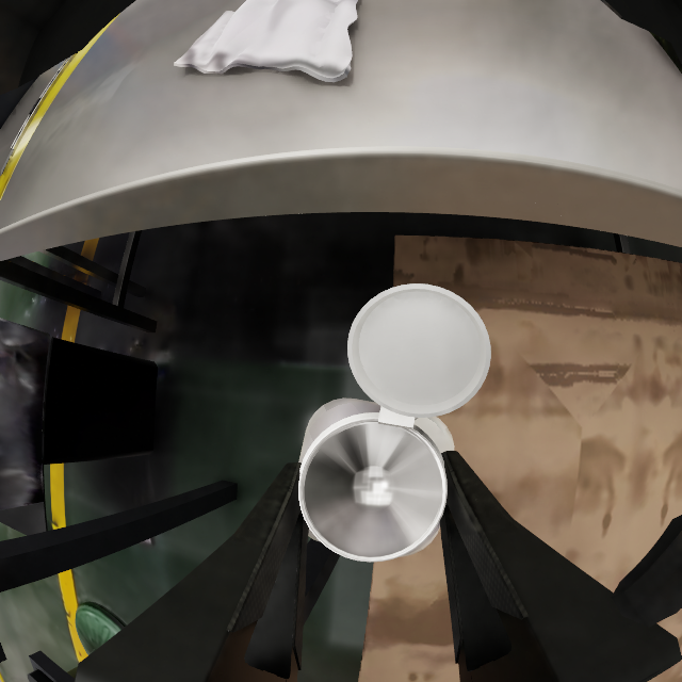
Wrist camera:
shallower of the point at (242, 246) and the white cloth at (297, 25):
The white cloth at (297, 25).
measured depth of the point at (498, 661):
4.2 cm.
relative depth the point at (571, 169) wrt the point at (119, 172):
-3.9 cm.
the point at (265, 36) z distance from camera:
12.6 cm.
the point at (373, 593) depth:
23.1 cm.
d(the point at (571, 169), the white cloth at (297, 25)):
14.0 cm.
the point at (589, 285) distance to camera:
24.4 cm.
